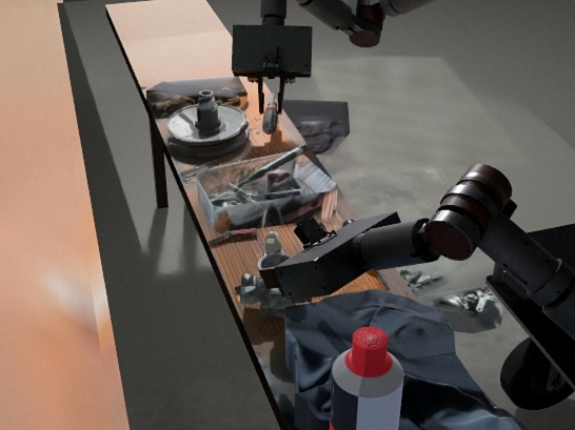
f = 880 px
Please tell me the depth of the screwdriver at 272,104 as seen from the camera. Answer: Approximately 1.63 m
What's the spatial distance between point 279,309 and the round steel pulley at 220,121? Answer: Approximately 0.54 m
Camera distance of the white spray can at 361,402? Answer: Approximately 0.81 m
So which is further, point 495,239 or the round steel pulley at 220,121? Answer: The round steel pulley at 220,121
